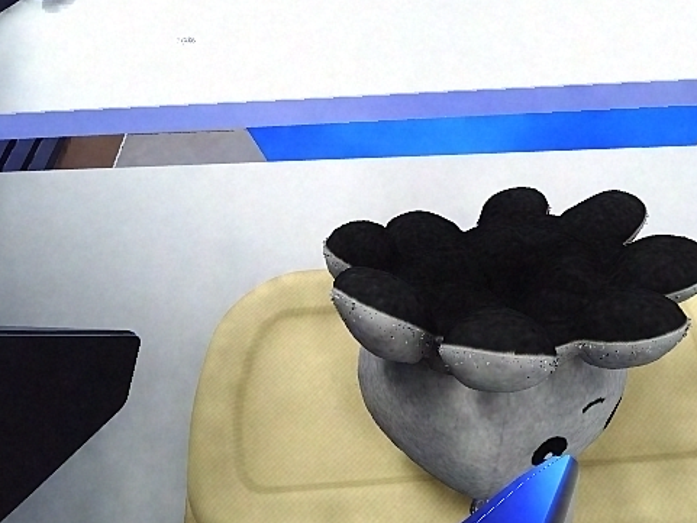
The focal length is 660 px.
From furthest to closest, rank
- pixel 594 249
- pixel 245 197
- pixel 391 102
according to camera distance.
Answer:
pixel 391 102, pixel 245 197, pixel 594 249

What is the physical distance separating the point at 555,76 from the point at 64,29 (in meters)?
0.256

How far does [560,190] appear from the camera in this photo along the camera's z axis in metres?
0.260

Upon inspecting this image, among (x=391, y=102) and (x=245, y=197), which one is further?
(x=391, y=102)

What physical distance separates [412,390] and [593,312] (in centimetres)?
3.9

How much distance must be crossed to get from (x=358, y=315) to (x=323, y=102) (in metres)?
0.222

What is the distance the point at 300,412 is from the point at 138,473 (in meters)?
0.080

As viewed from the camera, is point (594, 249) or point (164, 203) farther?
point (164, 203)

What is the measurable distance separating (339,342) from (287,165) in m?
0.121

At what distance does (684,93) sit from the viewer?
0.290 meters

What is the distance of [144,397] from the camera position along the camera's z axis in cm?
25.2

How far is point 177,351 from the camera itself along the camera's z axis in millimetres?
258

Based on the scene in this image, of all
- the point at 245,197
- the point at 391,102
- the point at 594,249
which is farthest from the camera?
the point at 391,102

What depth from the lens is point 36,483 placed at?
11.0 cm

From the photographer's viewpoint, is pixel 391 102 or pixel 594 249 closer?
pixel 594 249

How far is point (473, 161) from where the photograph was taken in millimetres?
276

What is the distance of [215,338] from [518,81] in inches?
7.29

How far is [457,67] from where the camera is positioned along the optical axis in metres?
0.307

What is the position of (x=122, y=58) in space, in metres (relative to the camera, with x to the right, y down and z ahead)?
(-0.111, -0.103, 0.349)

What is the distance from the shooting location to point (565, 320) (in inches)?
4.89

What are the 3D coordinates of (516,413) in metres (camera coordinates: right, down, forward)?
(0.033, 0.029, 0.127)

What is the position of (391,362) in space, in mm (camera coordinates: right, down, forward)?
(10, 20, 139)

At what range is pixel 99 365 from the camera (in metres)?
0.114
